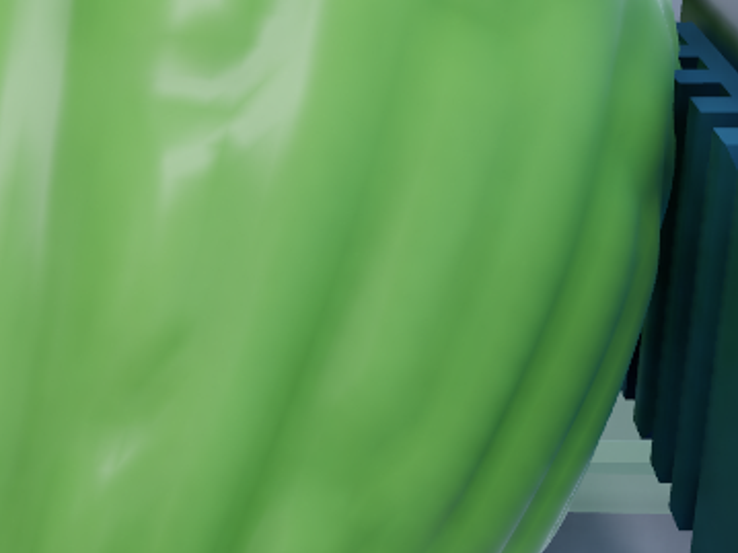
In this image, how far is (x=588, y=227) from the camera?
0.06 m

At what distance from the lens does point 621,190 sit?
0.07 meters

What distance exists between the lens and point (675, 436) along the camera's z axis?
0.245 ft

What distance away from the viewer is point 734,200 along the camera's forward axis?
0.206ft

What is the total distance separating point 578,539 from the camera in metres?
0.11

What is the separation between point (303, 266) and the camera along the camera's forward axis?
0.05 m

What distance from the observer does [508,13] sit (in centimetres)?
6.0

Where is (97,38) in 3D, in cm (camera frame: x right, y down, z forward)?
(-1.0, -0.9, 5.5)

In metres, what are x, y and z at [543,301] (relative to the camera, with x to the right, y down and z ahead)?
(0.007, 0.001, 0.059)

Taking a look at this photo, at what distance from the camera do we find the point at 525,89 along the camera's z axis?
5.9cm

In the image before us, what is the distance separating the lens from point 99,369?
51 mm

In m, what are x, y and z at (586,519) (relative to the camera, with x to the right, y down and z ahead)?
(0.016, 0.017, 0.109)

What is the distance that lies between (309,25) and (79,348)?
15 millimetres
